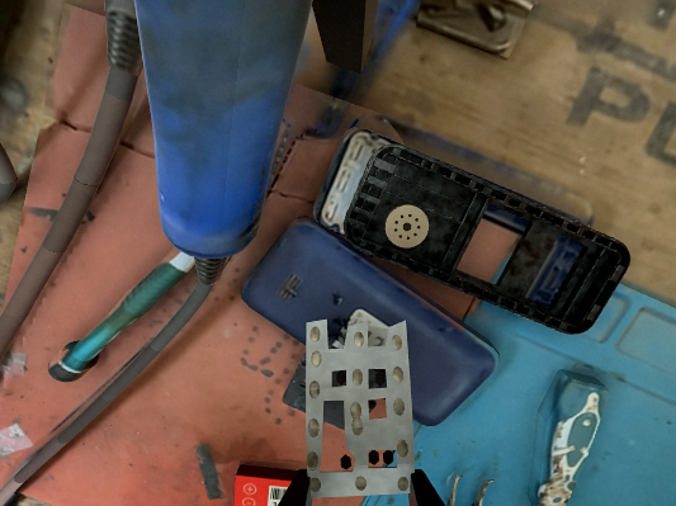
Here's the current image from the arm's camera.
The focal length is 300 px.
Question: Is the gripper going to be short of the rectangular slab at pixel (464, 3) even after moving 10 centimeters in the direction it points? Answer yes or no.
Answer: no

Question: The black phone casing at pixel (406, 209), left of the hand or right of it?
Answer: right

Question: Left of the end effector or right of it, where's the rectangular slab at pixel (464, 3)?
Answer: right

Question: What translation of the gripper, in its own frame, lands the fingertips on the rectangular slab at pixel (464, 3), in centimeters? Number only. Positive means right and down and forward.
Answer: 4.1, -15.9, 5.3

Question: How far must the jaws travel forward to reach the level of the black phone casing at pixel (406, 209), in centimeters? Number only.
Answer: 3.9

